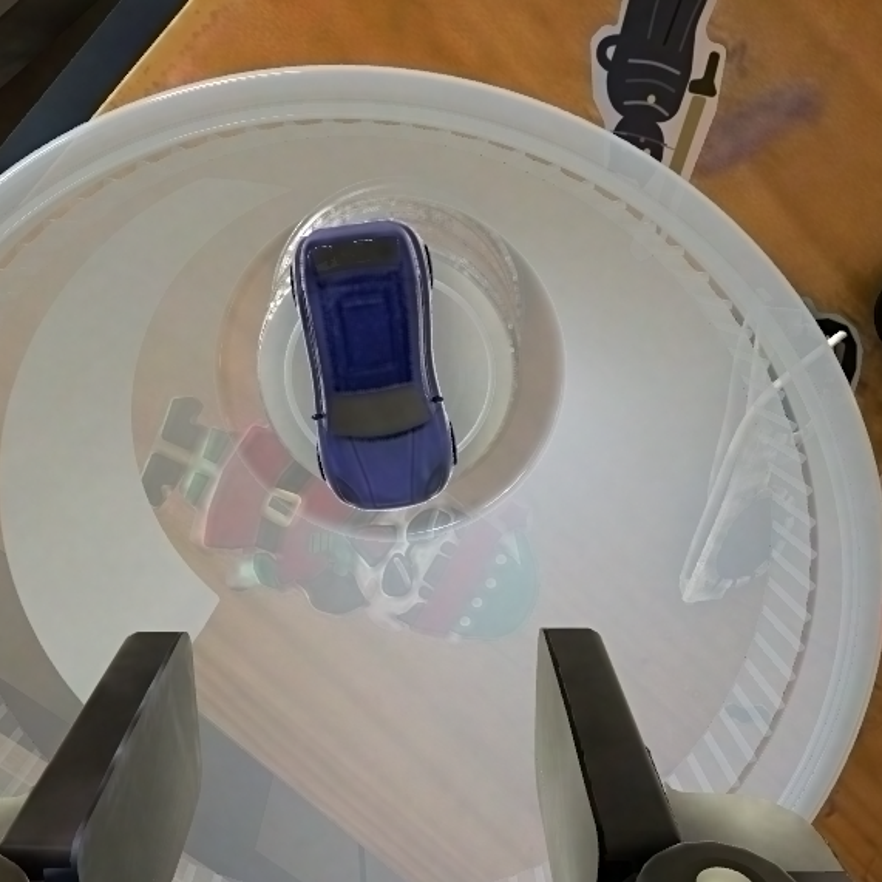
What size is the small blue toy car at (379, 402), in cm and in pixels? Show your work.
Real span ≈ 6.7 cm
Endpoints: (354, 224), (394, 509)
Span in pixels = √((394 − 354)² + (509 − 224)²) = 288 px
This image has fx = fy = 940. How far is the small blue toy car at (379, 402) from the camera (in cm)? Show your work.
Depth = focal length × real span ÷ span in pixels = 940 × 6.7 ÷ 288 = 21.9 cm
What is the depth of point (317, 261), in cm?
20.2
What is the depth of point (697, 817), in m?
0.077
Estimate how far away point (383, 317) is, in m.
0.205
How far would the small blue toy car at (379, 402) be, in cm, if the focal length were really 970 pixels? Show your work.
Depth = focal length × real span ÷ span in pixels = 970 × 6.7 ÷ 288 = 22.6 cm
